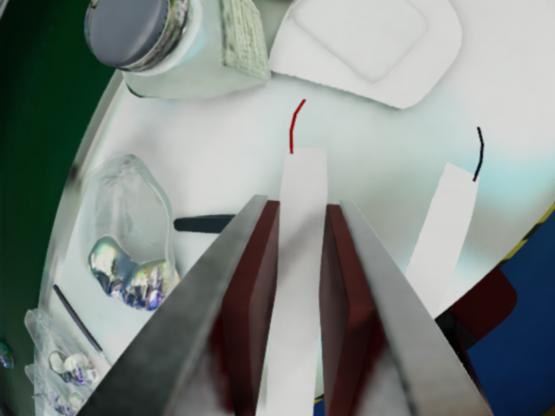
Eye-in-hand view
Q: How should the TCP move, along its own three axes, to reach the square container at [228, 45]?
A: left by 32mm / up by 64mm / forward by 60mm
Q: Is the fingertip distance to the clear plastic shell at [124, 217] shorter than 100mm?
A: no
Q: Forward distance along the approach axis, fingertips to the dark narrow strip at [96, 345]?
A: 173mm
Q: In the hand cam, gripper up or down to aim squarely at the dark narrow strip at [96, 345]?
A: down
Q: The dark narrow strip at [96, 345] sits on which side of the fingers, left or right?
A: left
